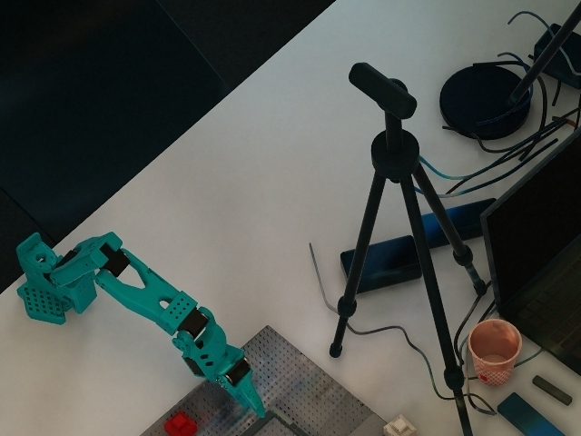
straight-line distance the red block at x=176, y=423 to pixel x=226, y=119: 0.56 meters
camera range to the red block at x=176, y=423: 2.61 meters
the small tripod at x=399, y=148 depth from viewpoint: 2.31 meters
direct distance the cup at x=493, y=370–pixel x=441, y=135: 0.46 meters
